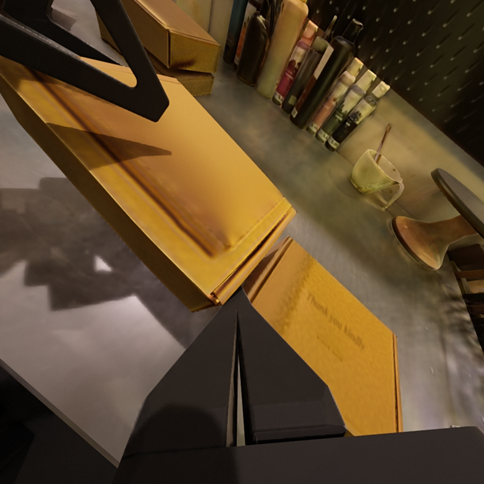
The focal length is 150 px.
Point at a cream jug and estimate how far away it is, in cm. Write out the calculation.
Position in the image: (384, 176)
Edges: (357, 161), (398, 196)
Apparent span = sqrt((398 - 357)**2 + (196 - 161)**2) = 54 px
True span ~ 14.7 cm
Depth = focal length * true span / apparent span = 150 * 14.7 / 54 = 40.8 cm
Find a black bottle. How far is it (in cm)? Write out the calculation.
Position in the image: (323, 72)
Edges: (317, 67), (336, 79)
Apparent span = sqrt((336 - 317)**2 + (79 - 67)**2) = 22 px
True span ~ 5.8 cm
Depth = focal length * true span / apparent span = 150 * 5.8 / 22 = 39.5 cm
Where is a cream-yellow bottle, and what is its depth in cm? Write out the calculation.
Position in the image: (286, 31)
Edges: (269, 43), (292, 51)
Apparent span = sqrt((292 - 269)**2 + (51 - 43)**2) = 24 px
True span ~ 6.5 cm
Depth = focal length * true span / apparent span = 150 * 6.5 / 24 = 40.6 cm
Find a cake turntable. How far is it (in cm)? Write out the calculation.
Position in the image: (426, 243)
Edges: (412, 258), (470, 190)
Apparent span = sqrt((470 - 412)**2 + (258 - 190)**2) = 89 px
True span ~ 22.3 cm
Depth = focal length * true span / apparent span = 150 * 22.3 / 89 = 37.6 cm
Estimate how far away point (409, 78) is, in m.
0.363
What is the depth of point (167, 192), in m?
0.088
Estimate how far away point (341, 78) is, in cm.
40.2
